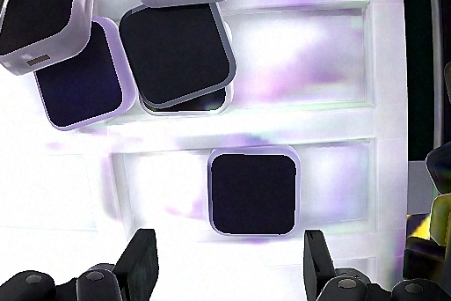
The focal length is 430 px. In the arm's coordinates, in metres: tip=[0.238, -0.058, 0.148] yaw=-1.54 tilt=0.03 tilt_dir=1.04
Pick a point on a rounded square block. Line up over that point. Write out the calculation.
Rounded square block: pixel (175, 70)
Spot straight below the gripper: (239, 204)
Gap right in the picture ≈ -0.028 m
Gap up in the picture ≈ 0.068 m
Picture right, in the arm's axes = (cos(yaw), sin(yaw)) = (cos(-1.54), sin(-1.54)) = (0.031, -1.000)
Picture up, in the arm's axes = (-sin(yaw), cos(yaw)) = (1.000, 0.031)
Move = gap right · picture right + gap up · picture up = -0.028 · (0.031, -1.000) + 0.068 · (1.000, 0.031) = (0.067, 0.030) m
New position = tip + move = (0.238, -0.058) + (0.067, 0.030) = (0.305, -0.028) m
Distance to move = √(0.067² + 0.030²) = 0.073 m
Lined up to begin with (within 0.02 m)? 0.073 ≥ 0.02, so no
